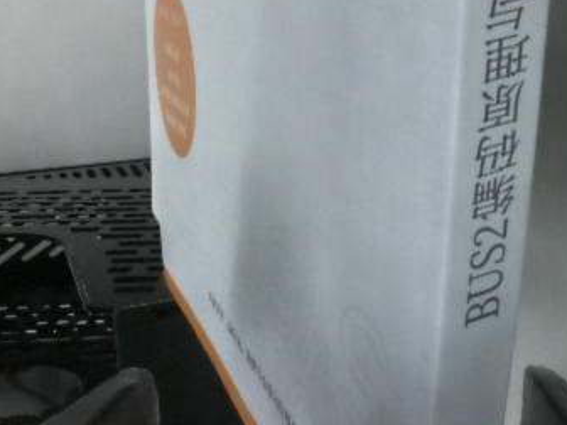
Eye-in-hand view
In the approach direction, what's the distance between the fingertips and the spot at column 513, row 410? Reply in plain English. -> 5 centimetres in the pointing direction.
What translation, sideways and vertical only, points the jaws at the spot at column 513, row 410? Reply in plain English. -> 5 centimetres right and 3 centimetres down in the gripper frame.
